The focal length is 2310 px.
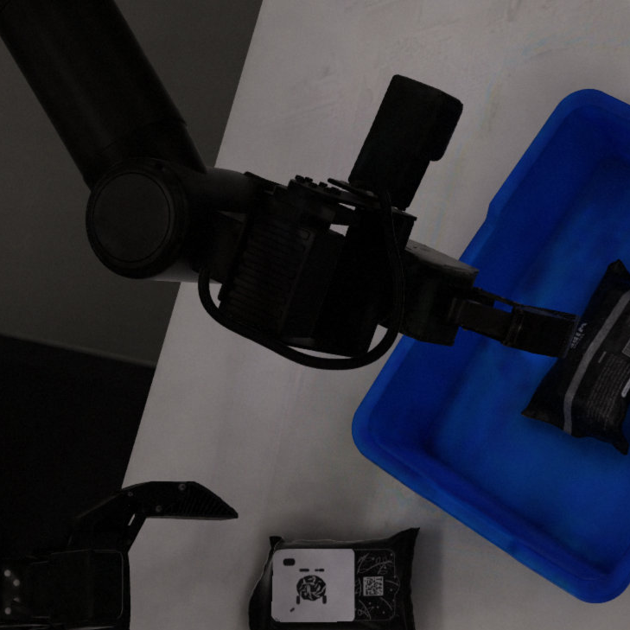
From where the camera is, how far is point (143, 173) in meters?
1.400

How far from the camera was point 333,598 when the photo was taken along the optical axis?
171.1cm

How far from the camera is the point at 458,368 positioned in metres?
1.746

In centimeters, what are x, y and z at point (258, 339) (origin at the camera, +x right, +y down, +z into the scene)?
(-3.3, 1.4, 137.8)

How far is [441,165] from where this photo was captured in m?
1.810

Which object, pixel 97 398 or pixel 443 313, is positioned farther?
pixel 97 398

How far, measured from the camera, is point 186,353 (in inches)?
72.71

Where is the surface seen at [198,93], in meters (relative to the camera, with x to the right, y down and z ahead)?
(-0.141, -0.267, 2.785)

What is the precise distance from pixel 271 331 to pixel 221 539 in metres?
0.438

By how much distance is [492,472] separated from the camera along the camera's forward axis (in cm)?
172.7

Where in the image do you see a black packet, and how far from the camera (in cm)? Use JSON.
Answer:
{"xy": [372, 581], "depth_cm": 171.2}

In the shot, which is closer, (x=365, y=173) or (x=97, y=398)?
(x=365, y=173)

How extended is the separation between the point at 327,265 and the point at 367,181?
0.067m

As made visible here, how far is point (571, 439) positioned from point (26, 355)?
2.853 feet

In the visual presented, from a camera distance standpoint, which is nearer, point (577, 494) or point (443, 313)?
point (443, 313)

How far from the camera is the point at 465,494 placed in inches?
66.15

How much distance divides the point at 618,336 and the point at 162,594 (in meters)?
0.411

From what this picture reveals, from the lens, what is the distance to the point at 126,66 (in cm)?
144.3
